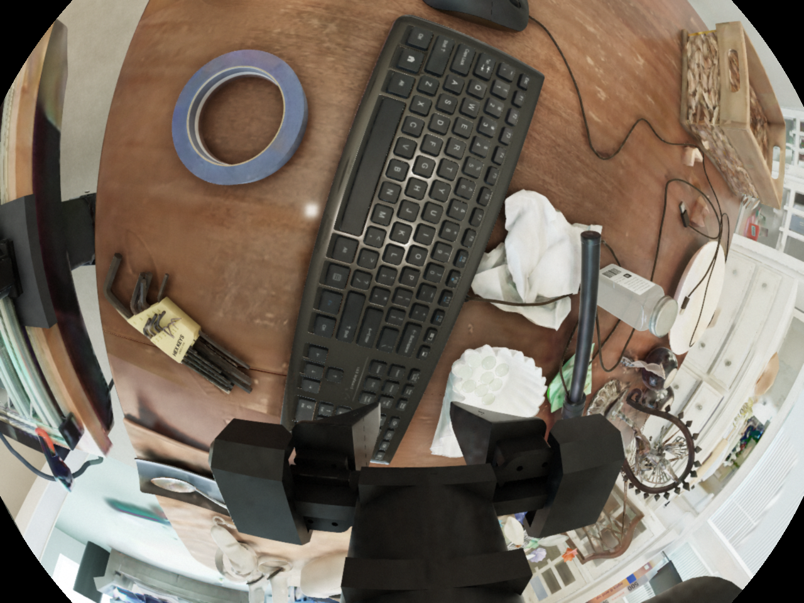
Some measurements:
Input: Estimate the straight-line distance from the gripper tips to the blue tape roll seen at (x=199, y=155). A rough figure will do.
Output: Approximately 10 inches
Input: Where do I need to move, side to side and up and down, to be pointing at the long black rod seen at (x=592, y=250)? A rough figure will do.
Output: Right 6 inches, up 4 inches
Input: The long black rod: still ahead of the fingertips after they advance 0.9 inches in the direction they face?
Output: Yes
